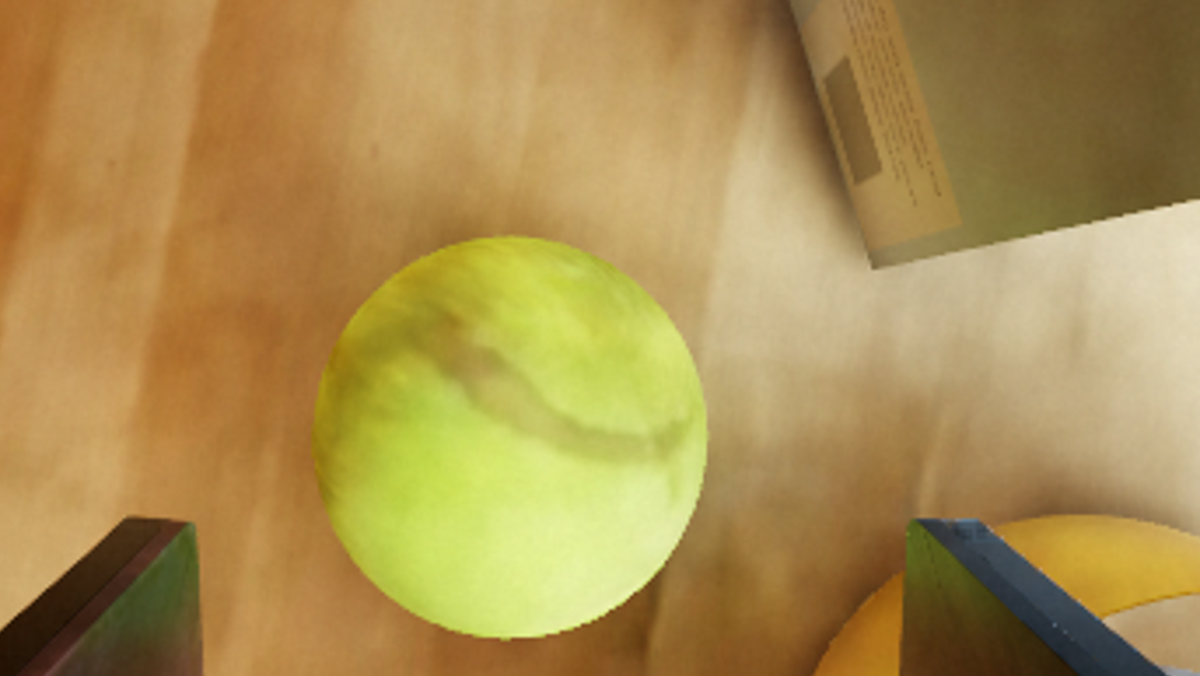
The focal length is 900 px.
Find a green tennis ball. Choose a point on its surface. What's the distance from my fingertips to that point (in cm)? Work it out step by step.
Where the fingertips would meet: pixel (550, 558), depth ~ 11.3 cm
Green tennis ball: pixel (565, 432), depth ~ 11.9 cm
Forward = object depth - fingertip depth = 11.9 - 11.3 = 0.6 cm
Right of the fingertips ~ 0.2 cm
Down from the fingertips ~ -1.5 cm
Total distance = sqrt(forward**2 + right**2 + down**2) = sqrt(0.6**2 + 0.2**2 + (-1.5)**2) = 1.6 cm
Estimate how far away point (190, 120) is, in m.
0.187
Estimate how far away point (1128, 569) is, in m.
0.142
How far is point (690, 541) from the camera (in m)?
0.178
